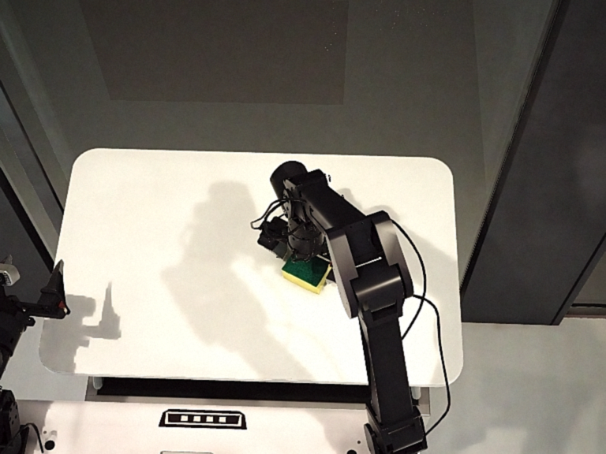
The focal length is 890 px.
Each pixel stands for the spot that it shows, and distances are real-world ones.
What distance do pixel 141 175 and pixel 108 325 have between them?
0.31 m

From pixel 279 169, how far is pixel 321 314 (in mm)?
281

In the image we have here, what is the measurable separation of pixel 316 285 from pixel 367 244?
0.41 m

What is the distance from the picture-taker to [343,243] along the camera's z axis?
1.11 meters

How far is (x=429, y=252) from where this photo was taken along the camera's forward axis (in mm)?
1599

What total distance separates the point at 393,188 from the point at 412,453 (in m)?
0.54

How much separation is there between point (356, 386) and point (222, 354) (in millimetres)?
356

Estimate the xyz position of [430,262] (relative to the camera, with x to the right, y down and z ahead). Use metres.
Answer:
(0.227, 0.064, 1.589)

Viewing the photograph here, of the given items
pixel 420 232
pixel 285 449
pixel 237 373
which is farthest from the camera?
pixel 420 232

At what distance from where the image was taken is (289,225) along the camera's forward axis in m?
1.41

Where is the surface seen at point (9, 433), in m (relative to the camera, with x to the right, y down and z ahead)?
(-0.428, 0.301, 1.303)

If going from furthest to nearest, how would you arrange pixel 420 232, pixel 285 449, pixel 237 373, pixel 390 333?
pixel 420 232
pixel 237 373
pixel 285 449
pixel 390 333

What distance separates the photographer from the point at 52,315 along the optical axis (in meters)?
1.32

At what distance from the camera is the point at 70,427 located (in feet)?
4.58

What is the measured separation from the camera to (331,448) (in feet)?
4.53

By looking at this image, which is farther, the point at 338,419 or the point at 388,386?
the point at 338,419

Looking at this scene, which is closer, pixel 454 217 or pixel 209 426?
pixel 209 426

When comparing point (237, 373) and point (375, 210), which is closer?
point (237, 373)

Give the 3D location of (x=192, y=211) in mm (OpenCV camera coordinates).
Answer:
(-204, -28, 1640)

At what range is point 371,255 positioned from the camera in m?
1.14

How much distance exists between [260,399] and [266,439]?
350 mm

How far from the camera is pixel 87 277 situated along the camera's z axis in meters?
1.57

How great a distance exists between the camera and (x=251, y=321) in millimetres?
1534
